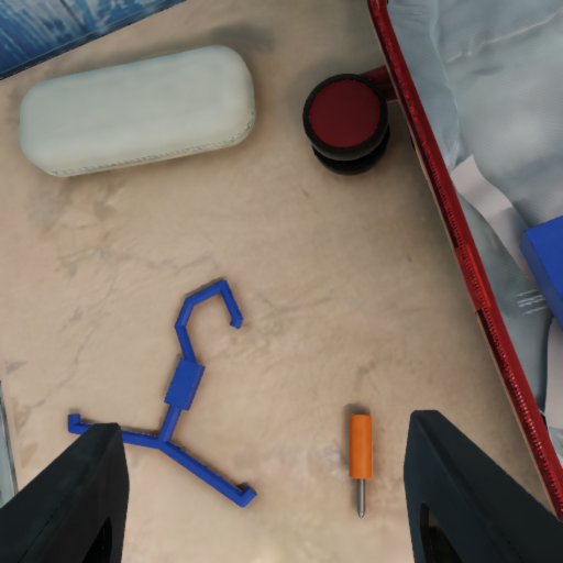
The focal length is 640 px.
(1) If I drew a straight line from the hanger located at column 179, row 392 to the orange cylinder located at column 362, row 443, how long would it be? A rough figure will do.
Solution: ~13cm.
(2) If I drew a straight line from the point at column 81, row 98 to the light green glasses case located at column 189, row 116, how long would it be? A rough figure will do.
Solution: ~9cm.
(3) If I drew a straight line from the point at column 69, row 116 to the point at column 214, row 533, how long would it be? A rough figure will do.
Solution: ~31cm.
(4) If I drew a straight line from the point at column 211, row 506 to the point at column 395, row 500, how long would it be? A rough figure will do.
Solution: ~12cm.
(5) If I drew a straight line from the point at column 476, row 498 to the point at column 431, row 280, how long would it be? A rough figure will do.
Solution: ~36cm.
(6) Camera-to-light green glasses case located at column 189, row 116 range? A rough figure will do.
Solution: ~44cm.
(7) Is the camera closer to the orange cylinder located at column 362, row 443 than to the point at column 69, row 116? (yes/no)
Solution: Yes.
(8) Does the hanger located at column 179, row 392 fall at a range of less than 60cm from the camera? (yes/no)
Solution: Yes.
